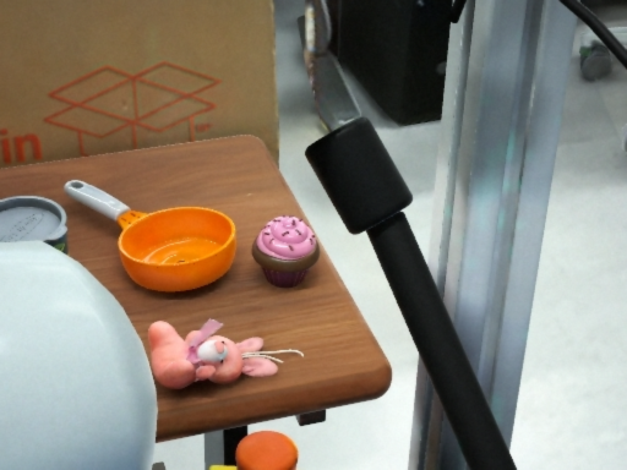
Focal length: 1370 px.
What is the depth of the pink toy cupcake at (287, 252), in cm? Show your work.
True size: about 5.1 cm
Opposite edges: (268, 221), (303, 278)
Size in pixels = sqrt((303 - 268)^2 + (278 - 221)^2) = 67 px
Depth = focal length * true size / size in pixels = 1370 * 5.1 / 67 = 104.3 cm
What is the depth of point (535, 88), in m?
0.559
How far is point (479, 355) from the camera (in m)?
0.639
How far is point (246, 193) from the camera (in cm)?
114.6
